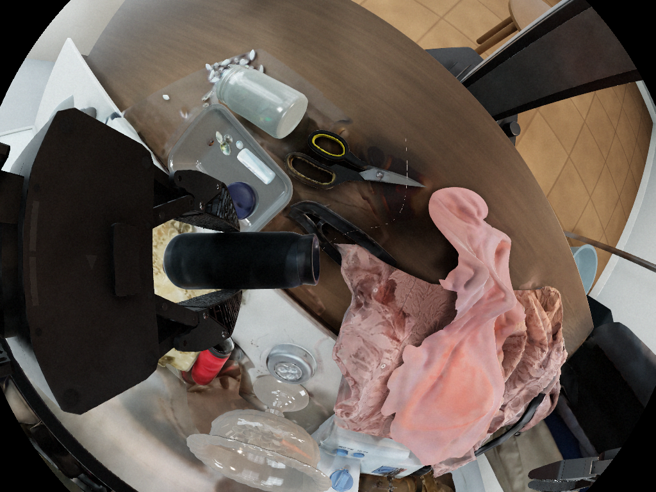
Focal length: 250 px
**Question:** What does the dark cylinder @ column 208, row 271 measure across? Tell me briefly.
**Answer:** My estimate is 0.042 metres.

**Question:** Which of the two, the round silver puck light @ column 289, row 358 or the dark cylinder @ column 208, row 271, is further from the camera? Tell me briefly.
**Answer:** The round silver puck light, by depth.

**Question:** How far does the camera sit from the clear glass footed bowl @ column 264, row 442? Tell me briefly.
**Answer:** I'd say 0.212 metres.

**Question:** Say the depth of the scissors @ column 345, row 175. Tell me briefly.
**Answer:** Close to 0.311 metres.

